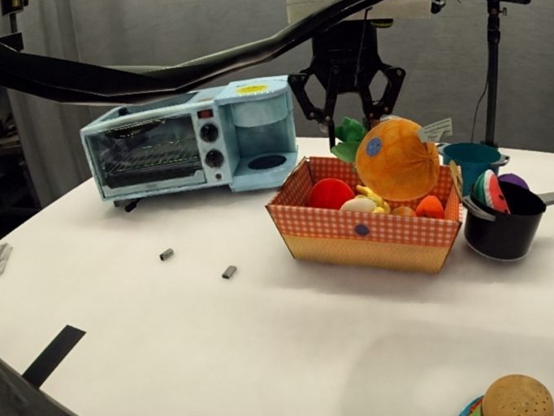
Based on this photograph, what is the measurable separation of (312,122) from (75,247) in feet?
3.514

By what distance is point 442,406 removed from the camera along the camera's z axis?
321mm

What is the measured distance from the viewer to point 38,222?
0.895 meters

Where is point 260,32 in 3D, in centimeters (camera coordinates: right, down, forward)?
(-8.0, -68.7, 143.4)

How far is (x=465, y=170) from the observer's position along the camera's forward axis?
0.625 m

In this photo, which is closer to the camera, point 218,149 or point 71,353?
point 71,353

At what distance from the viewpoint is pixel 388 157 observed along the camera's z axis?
363mm

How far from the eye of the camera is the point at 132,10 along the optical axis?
159.6cm

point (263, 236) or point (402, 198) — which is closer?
point (402, 198)

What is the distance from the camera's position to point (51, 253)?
0.731m

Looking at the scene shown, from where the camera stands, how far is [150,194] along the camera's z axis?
2.707 feet

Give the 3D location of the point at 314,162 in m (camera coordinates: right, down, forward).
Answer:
(0.064, -0.079, 0.665)

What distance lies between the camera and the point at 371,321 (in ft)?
1.465

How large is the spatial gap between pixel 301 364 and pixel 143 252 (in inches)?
15.41

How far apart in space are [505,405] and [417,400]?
0.106 meters

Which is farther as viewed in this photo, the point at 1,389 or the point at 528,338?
the point at 1,389

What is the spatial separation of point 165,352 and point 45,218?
67.3 cm
